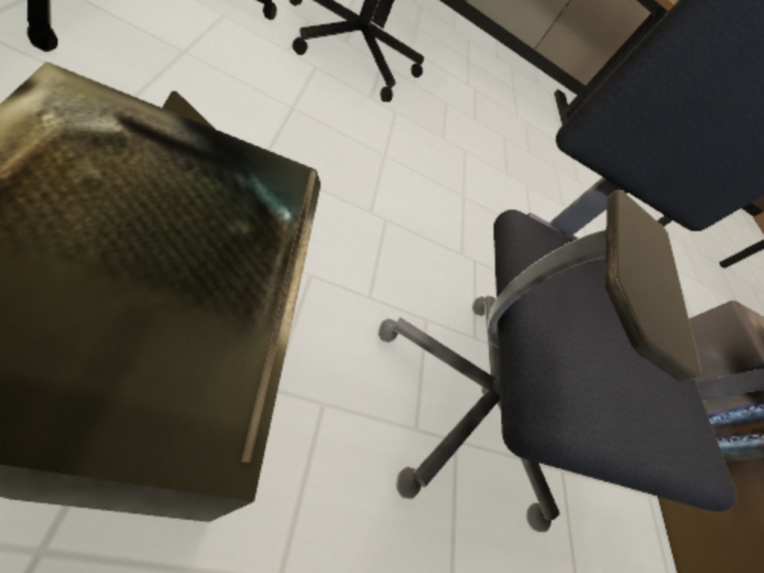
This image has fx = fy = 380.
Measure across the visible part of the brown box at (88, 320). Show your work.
Real size ≈ 39.2 cm
Endpoints: (50, 504), (136, 97)
Size in pixels = √((136 − 50)² + (504 − 97)²) = 416 px
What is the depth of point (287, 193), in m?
0.401
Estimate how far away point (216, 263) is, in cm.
32.5
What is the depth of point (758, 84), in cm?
57.4
